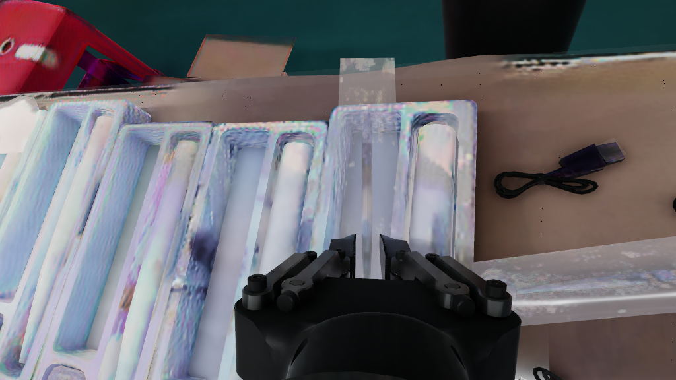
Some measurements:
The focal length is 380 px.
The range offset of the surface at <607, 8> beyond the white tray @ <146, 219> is 80.1 cm.
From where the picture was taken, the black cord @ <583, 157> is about 25.5 cm away.
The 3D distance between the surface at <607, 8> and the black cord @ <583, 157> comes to 118.2 cm.
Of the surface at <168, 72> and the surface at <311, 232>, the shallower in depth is the surface at <311, 232>.
